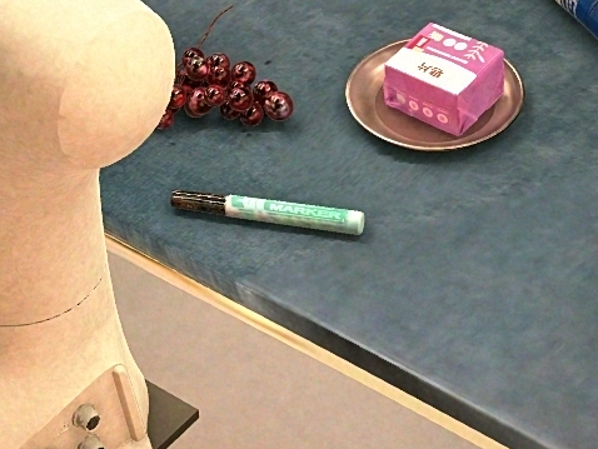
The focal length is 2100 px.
Is the metal plate near (420, 138) out past 70 cm from the camera?
A: No
B: Yes
B: Yes
Find the distance between point (498, 398) and the camera.
A: 141 cm
B: 199 cm
C: 101 cm
A: 141 cm
The metal plate near (420, 138) to point (118, 392), how far?
A: 18 cm
B: 38 cm
B: 38 cm
Compare the depth of point (118, 392) and point (554, 128). Which is farther?
A: point (118, 392)
B: point (554, 128)
B: point (554, 128)
Point (18, 423) from point (429, 397), distance?
A: 17 cm
B: 29 cm
B: 29 cm
Is point (18, 423) nearer to the camera than point (143, 224), or the other way round?
A: point (143, 224)
B: point (18, 423)
B: point (18, 423)
Say how far point (481, 330) is from point (143, 224).
A: 120 cm
B: 57 cm
C: 253 cm
D: 27 cm
D: 27 cm
